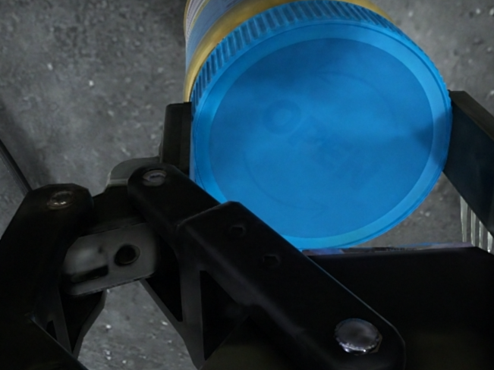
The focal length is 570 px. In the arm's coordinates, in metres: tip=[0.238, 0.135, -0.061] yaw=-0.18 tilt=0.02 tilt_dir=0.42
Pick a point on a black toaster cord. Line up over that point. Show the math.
Black toaster cord: at (25, 184)
Going straight down, the gripper lands at: (305, 108)
Error right in the image ≈ -0.125 m
Error up in the image ≈ -0.080 m
Image right, in the arm's axes = (cos(yaw), sin(yaw)) = (cos(-0.18), sin(-0.18)) = (0.984, -0.179)
Image up, in the arm's axes = (-sin(yaw), cos(yaw)) = (0.179, 0.984)
Move = error right × image right + error up × image up = -0.125 × (0.984, -0.179) + (-0.080) × (0.179, 0.984) = (-0.137, -0.056) m
Target = tip + move = (0.238, 0.135) + (-0.137, -0.056) = (0.101, 0.079) m
Length of the move = √((-0.137)² + (-0.056)²) = 0.148 m
Lined up already (within 0.02 m)? 0.148 ≥ 0.02, so no
